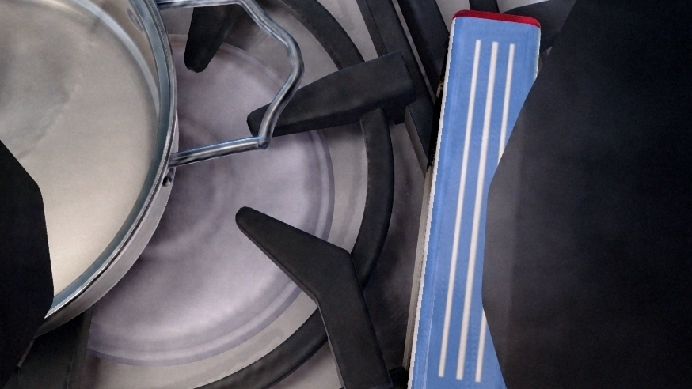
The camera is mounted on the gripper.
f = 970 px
> distance camera the surface at (x=218, y=300)
21.8 cm
> What is the depth value of the surface at (x=426, y=231)?
17.1 cm
> Say whether the surface at (x=554, y=111) is located less than 10 cm from the camera that shot this. (yes/no)
yes
